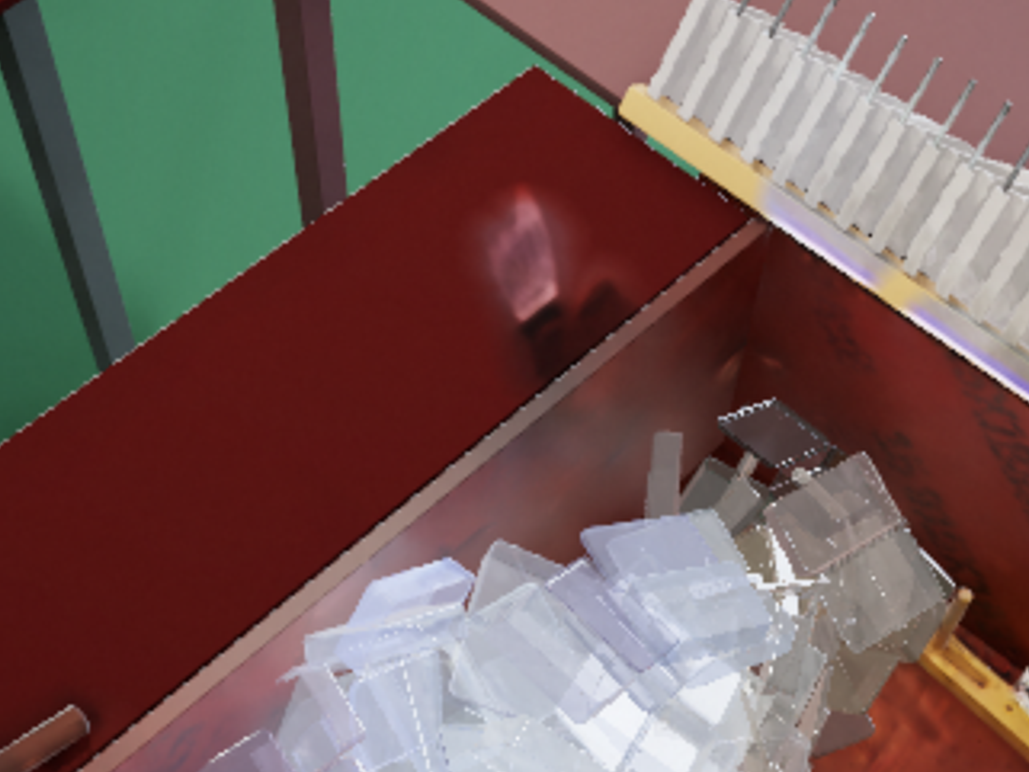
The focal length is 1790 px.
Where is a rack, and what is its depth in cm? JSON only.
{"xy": [835, 245], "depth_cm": 122.3}
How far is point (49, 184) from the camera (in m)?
1.99
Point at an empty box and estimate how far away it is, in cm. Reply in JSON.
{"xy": [524, 626], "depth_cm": 112.2}
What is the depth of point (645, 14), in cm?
134.2
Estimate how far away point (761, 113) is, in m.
1.24
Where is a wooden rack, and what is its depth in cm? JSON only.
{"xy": [985, 693], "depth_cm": 138.9}
